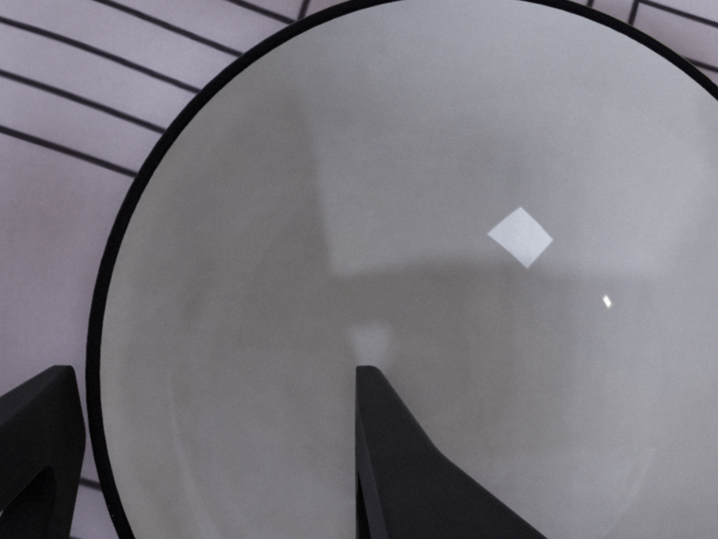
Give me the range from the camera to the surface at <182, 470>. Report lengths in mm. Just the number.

155

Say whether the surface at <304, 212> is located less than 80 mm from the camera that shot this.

no

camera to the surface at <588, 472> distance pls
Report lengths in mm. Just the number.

180

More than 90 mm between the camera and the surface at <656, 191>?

yes

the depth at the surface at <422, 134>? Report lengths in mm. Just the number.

178

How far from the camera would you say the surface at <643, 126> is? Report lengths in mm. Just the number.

166

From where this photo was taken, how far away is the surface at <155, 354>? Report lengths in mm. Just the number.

154

